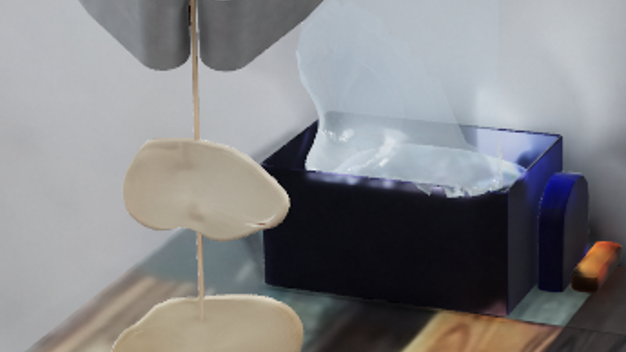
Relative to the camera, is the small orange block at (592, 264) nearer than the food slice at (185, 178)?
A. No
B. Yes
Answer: A.
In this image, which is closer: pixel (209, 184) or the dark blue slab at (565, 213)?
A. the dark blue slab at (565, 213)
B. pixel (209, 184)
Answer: B.
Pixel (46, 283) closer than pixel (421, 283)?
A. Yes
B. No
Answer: B.
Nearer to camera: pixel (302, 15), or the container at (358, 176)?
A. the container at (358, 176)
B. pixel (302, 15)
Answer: B.
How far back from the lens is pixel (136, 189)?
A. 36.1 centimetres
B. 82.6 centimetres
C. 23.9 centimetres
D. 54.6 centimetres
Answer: B.
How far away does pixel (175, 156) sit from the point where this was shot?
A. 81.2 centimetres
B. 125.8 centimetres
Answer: A.
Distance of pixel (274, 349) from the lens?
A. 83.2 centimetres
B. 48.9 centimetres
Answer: A.
